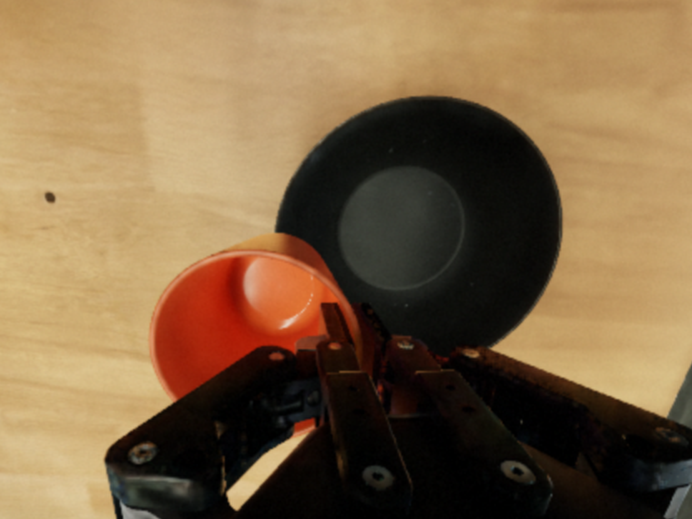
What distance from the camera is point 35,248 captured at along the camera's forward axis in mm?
327

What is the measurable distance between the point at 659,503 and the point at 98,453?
46.8 cm

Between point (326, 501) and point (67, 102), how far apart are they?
34.5cm

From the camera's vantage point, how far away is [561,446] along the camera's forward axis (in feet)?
0.377

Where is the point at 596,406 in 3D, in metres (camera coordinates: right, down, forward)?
(0.059, 0.037, 0.104)

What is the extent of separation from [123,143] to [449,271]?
265mm

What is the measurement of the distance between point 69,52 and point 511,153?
0.305 meters

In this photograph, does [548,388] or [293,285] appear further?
[293,285]

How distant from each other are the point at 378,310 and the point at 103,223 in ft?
0.765

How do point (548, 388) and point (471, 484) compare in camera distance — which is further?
point (548, 388)

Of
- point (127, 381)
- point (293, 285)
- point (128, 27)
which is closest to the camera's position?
point (293, 285)

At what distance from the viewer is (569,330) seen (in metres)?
0.352

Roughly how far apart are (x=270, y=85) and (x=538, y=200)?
0.190m

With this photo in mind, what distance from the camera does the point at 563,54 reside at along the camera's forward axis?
301 mm

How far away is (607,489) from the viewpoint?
3.19 inches

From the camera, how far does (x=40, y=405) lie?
0.369 metres

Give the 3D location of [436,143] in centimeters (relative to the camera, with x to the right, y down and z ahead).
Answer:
(5.6, -7.3, 29.5)

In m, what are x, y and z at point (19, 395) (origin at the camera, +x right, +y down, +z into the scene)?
(-0.332, 0.137, 0.366)

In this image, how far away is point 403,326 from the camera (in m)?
0.322

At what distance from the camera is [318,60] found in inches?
11.70

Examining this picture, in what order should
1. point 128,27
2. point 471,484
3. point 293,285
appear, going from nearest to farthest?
point 471,484
point 293,285
point 128,27

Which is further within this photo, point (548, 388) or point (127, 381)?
point (127, 381)

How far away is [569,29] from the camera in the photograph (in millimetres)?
297
